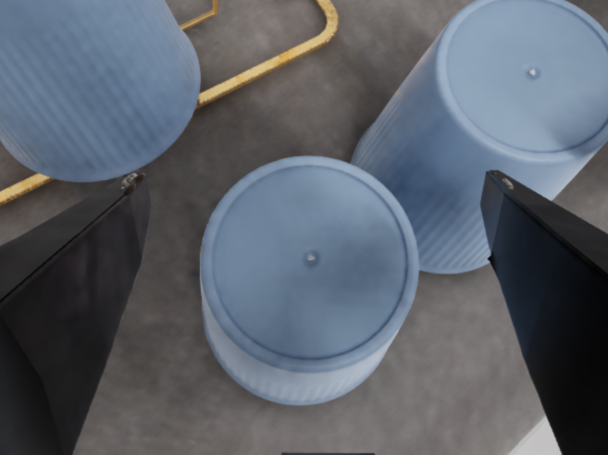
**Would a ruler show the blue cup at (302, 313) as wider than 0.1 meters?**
nope

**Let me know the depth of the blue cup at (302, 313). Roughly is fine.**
6 inches

